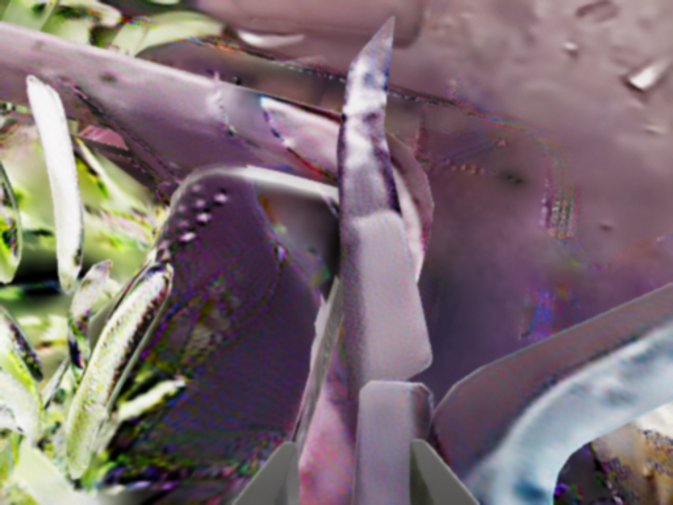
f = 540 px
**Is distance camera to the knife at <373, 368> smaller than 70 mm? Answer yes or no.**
No

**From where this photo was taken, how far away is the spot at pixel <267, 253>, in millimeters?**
About 173 mm from the camera.

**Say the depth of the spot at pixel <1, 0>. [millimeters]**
The depth is 462 mm.

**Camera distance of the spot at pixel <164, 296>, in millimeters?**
The spot at pixel <164, 296> sits about 129 mm away.

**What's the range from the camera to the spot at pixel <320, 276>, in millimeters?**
171 mm.

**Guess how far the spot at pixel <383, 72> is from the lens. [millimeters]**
Around 180 mm.

